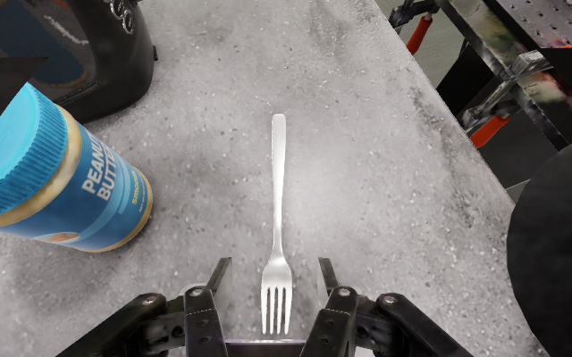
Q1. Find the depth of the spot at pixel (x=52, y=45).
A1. Approximately 8.0 in.

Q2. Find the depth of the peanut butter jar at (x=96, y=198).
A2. Approximately 6.9 in.

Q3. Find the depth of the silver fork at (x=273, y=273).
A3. Approximately 8.8 in.

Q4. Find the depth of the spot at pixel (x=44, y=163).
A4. Approximately 5.4 in.

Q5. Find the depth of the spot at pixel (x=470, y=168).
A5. Approximately 10.3 in.

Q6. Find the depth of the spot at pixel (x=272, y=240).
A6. Approximately 9.3 in.

